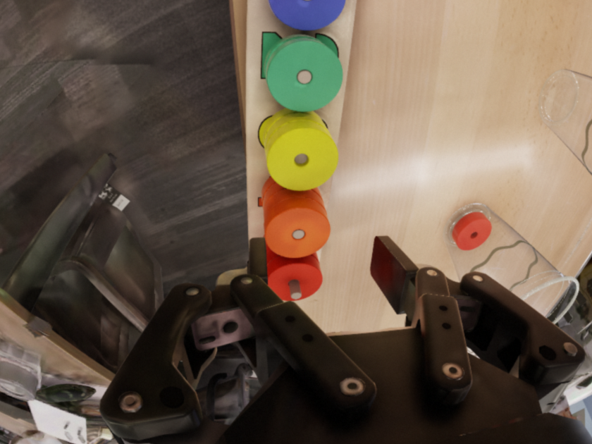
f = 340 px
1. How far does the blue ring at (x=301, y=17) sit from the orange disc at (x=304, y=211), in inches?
3.9 inches
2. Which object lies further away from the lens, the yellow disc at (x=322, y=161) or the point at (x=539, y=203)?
The point at (x=539, y=203)
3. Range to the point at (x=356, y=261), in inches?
11.3 inches
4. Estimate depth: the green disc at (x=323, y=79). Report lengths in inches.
6.1 inches
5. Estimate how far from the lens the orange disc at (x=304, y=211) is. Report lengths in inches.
7.0 inches
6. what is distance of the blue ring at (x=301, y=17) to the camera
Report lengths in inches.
5.6 inches
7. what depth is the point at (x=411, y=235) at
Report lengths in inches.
10.8 inches
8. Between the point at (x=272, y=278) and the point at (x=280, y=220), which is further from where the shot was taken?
The point at (x=272, y=278)
